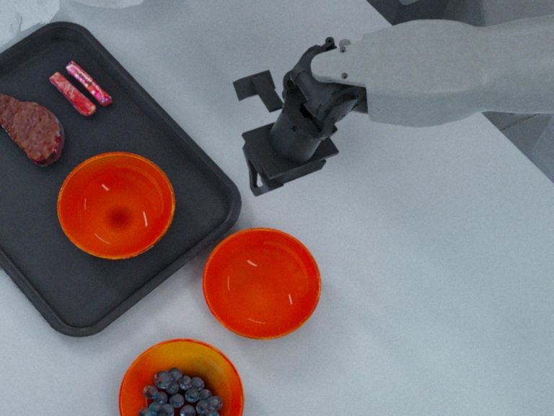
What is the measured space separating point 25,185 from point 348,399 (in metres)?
0.527

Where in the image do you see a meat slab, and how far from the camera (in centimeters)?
(43, 139), 146.0 centimeters

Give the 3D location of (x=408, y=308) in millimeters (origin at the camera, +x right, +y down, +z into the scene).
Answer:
(177, 134, 1419)

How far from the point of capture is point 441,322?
1.414 metres

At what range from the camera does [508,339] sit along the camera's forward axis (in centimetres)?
141.0

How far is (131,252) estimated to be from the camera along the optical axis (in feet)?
4.581

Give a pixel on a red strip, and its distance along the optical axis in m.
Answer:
(101, 93), 1.501 m

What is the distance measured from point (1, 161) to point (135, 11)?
0.311 metres

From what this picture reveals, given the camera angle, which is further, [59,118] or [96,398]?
[59,118]

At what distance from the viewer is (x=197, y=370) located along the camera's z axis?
4.423 feet

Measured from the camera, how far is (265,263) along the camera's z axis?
1.418 metres

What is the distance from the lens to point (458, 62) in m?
1.095

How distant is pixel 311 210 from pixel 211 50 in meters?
0.295

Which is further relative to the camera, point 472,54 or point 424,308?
point 424,308

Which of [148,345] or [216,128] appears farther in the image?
[216,128]

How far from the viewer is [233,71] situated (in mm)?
1553

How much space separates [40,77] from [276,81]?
1.125ft

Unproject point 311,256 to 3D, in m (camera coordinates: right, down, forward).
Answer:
(0.046, 0.064, 1.378)

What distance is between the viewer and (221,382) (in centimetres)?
133.8
